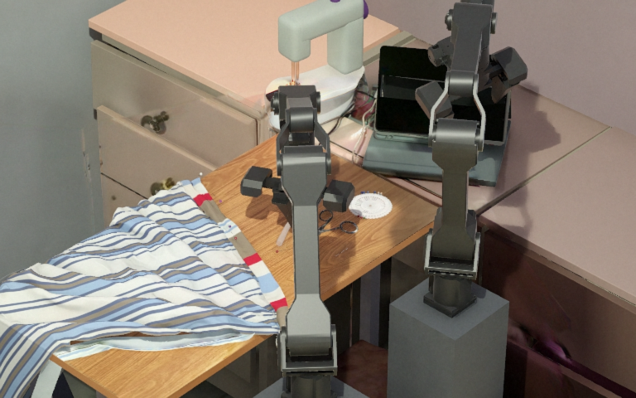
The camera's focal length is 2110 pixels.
So which is further, the surface at x=456, y=75 or the surface at x=537, y=176?
The surface at x=537, y=176
Tell me if the white round pin wheel at x=380, y=203 is farther away than the surface at x=33, y=95.
No
the camera and the surface at x=108, y=371 more than 200 cm apart?
Yes
